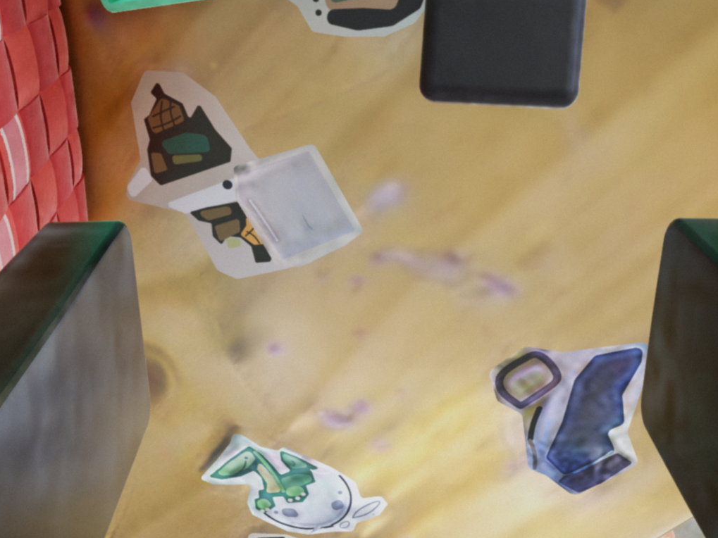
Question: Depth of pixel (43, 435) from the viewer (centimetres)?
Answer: 5.3 cm

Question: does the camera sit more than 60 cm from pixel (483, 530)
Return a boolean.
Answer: False

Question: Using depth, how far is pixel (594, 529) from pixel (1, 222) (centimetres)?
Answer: 23.7 cm

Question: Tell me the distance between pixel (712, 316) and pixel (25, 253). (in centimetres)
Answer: 5.4 cm

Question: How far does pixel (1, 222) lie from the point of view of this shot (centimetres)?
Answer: 17.9 cm

